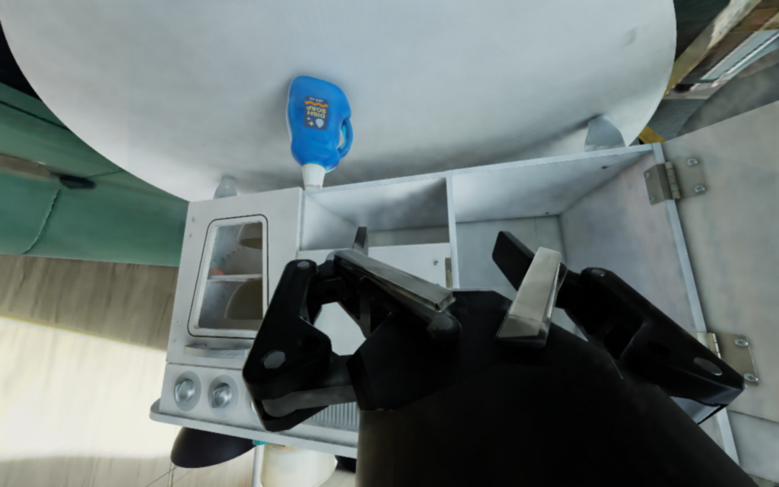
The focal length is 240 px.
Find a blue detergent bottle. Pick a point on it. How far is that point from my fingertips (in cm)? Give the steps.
Where the fingertips would meet: pixel (429, 232), depth: about 17.1 cm
Blue detergent bottle: pixel (328, 115), depth: about 26.3 cm
Ahead = object depth - fingertip depth = 26.3 - 17.1 = 9.2 cm
Right of the fingertips: about -9.7 cm
Down from the fingertips: about -13.4 cm
Total distance = sqrt(ahead^2 + right^2 + down^2) = sqrt(9.2^2 + (-9.7)^2 + (-13.4)^2) = 18.9 cm
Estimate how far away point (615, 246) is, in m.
0.366
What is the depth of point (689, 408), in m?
0.070
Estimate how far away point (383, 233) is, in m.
0.666
